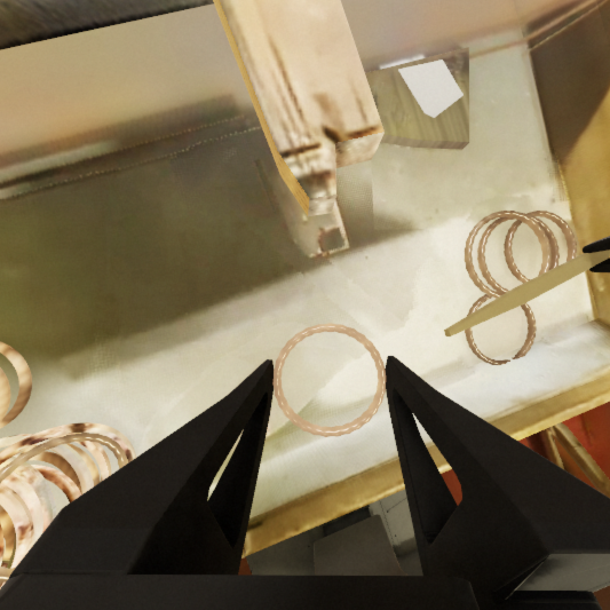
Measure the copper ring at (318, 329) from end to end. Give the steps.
Real size ≈ 5.6 cm
Edges: (329, 322), (329, 436)
Size in the image = 436 − 322 = 114 px
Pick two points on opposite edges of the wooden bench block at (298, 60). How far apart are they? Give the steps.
Real size ≈ 2.9 cm
Edges: (245, 81), (353, 39)
Size in the image = √((353 − 245)² + (81 − 39)²) = 116 px
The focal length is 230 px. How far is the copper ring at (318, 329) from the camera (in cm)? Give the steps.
Depth = focal length × real size / size in the image = 230 × 5.6 / 114 = 11.3 cm
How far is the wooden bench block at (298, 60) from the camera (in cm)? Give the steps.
Depth = focal length × real size / size in the image = 230 × 2.9 / 116 = 5.8 cm
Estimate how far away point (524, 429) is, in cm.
14.3
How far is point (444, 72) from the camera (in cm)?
16.1
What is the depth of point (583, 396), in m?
0.15
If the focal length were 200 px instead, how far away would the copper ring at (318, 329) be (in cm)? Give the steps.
Depth = focal length × real size / size in the image = 200 × 5.6 / 114 = 9.8 cm
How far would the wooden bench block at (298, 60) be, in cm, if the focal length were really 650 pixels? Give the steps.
Depth = focal length × real size / size in the image = 650 × 2.9 / 116 = 16.2 cm
